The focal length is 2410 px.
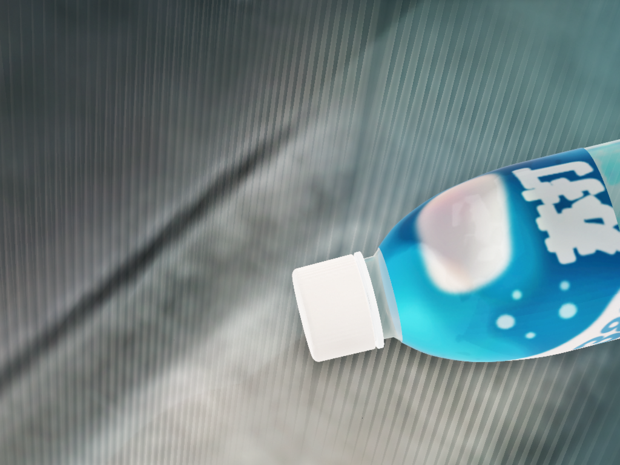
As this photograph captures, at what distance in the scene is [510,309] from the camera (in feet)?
2.374

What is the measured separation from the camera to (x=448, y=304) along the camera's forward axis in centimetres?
72.5

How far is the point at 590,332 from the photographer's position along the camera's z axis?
28.90 inches

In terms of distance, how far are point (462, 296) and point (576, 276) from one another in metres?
0.035

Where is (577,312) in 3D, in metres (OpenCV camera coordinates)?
(0.081, 0.024, 0.727)

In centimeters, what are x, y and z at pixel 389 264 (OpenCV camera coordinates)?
(2.4, 1.0, 73.5)

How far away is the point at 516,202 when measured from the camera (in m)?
0.727

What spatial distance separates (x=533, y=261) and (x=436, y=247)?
0.097ft

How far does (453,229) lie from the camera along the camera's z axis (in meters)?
0.727

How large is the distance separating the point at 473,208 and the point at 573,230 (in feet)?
0.103

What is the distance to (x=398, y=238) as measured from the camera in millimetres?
737

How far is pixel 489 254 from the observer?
722 millimetres

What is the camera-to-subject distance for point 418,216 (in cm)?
73.8

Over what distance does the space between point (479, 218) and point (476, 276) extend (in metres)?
0.018

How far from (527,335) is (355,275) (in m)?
0.055

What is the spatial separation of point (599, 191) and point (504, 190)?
0.094ft

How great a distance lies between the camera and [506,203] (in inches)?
28.64

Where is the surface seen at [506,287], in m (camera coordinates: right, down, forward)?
(0.059, 0.017, 0.721)
